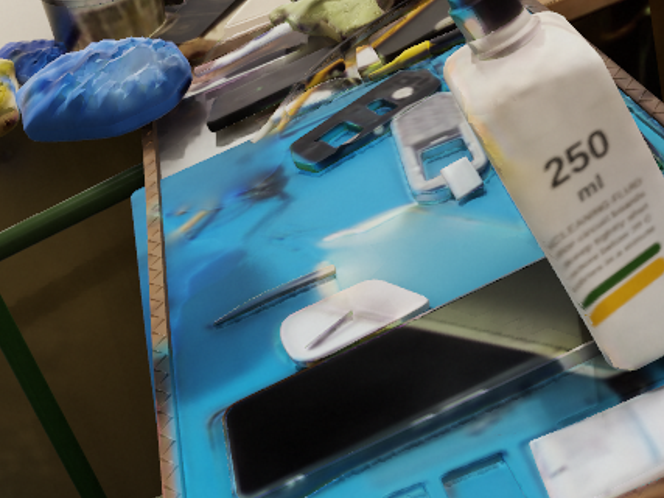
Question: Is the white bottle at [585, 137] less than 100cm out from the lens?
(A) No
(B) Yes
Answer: B

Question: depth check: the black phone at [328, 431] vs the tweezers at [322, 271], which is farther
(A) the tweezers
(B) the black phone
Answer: A

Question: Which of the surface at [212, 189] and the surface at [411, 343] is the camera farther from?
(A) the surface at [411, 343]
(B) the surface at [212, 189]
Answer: B

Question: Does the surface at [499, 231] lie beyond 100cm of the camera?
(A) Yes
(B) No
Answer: B

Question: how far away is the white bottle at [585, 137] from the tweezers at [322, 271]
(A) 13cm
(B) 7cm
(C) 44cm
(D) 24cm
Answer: D

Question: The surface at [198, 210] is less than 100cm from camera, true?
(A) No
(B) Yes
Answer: B

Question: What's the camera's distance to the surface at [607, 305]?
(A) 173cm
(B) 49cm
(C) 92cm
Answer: B

